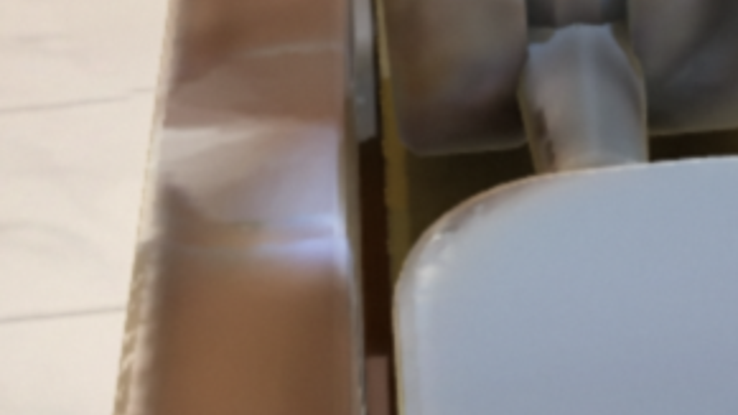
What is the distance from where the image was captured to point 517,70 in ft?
0.614

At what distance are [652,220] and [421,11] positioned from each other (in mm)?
69

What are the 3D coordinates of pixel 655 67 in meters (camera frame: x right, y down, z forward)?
(0.031, -0.015, 0.187)

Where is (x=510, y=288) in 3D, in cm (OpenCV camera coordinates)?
(0.9, 0.5, 11.6)

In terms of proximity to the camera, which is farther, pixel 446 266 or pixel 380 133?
pixel 380 133

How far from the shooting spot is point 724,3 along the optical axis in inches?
7.22

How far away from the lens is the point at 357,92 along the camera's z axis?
23.6 cm

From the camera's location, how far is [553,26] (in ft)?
0.611

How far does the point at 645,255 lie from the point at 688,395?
0.014 m

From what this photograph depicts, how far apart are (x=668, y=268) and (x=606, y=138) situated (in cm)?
6.2

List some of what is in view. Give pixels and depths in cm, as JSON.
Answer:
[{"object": "grey caster", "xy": [589, 16], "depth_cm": 18.5}]

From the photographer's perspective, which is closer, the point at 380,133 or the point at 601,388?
the point at 601,388

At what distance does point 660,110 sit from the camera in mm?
193

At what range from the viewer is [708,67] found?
0.615ft

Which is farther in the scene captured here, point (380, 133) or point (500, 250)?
point (380, 133)

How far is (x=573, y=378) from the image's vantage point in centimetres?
10.8

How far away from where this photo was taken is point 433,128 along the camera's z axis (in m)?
0.194
